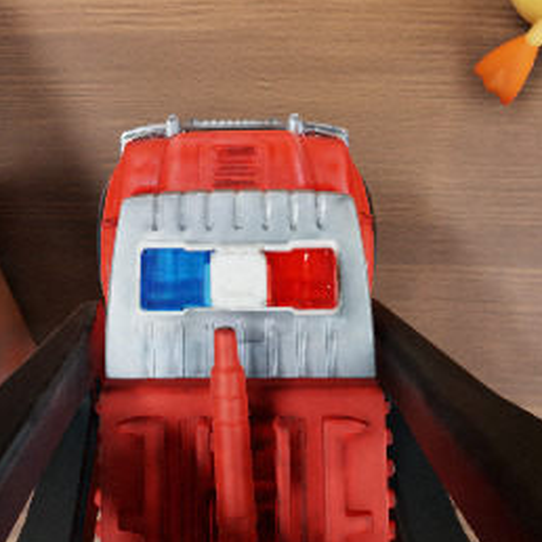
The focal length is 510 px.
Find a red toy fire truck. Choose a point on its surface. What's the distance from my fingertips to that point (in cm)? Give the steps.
Where the fingertips would meet: pixel (237, 329), depth ≈ 9.9 cm
Red toy fire truck: pixel (206, 232), depth ≈ 7.8 cm
Ahead = object depth − fingertip depth = 7.8 − 9.9 = -2.1 cm
Right of the fingertips ≈ -0.6 cm
Down from the fingertips ≈ -2.0 cm
Distance = √(ahead² + right² + down²) = √((-2.1)² + (-0.6)² + (-2.0)²) = 3.0 cm
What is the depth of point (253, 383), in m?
0.078
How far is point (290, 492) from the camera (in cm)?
7.5
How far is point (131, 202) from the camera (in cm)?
8.0
